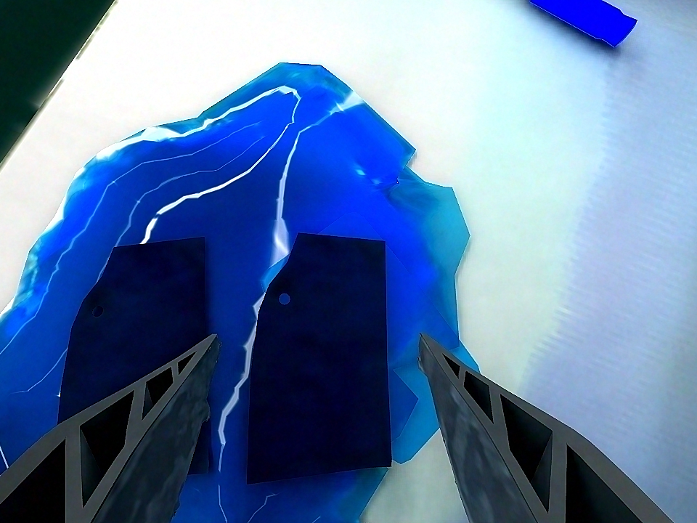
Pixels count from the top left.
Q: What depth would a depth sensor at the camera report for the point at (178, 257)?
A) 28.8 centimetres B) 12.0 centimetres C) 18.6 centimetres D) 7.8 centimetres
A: B)
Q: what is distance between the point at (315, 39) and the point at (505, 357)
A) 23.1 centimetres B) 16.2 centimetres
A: B)
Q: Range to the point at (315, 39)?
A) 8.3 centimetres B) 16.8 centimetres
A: B)
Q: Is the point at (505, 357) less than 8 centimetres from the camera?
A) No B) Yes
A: A)
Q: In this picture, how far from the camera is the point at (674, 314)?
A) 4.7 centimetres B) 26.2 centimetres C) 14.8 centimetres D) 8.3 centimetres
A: C)
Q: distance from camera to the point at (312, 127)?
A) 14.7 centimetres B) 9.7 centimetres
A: A)
